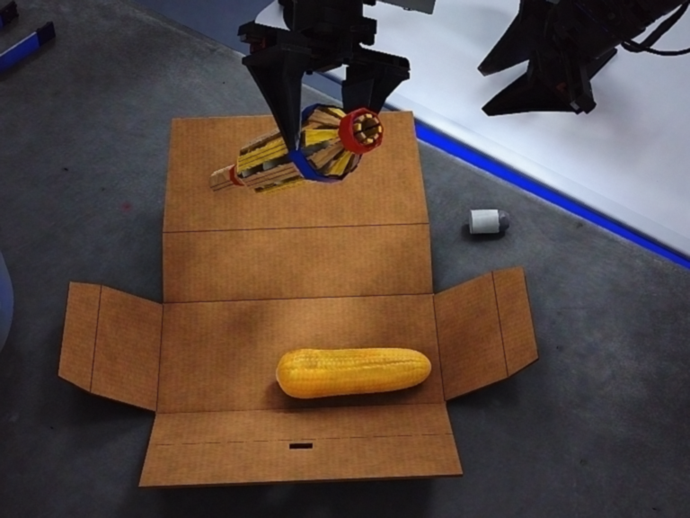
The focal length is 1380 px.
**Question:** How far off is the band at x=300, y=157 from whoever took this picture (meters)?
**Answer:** I'd say 1.10m.

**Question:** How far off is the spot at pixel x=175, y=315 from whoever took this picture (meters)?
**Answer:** I'd say 1.27m.

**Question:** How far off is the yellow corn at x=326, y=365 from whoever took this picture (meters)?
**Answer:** I'd say 1.18m.

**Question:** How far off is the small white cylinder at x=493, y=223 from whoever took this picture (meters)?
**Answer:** I'd say 1.33m.

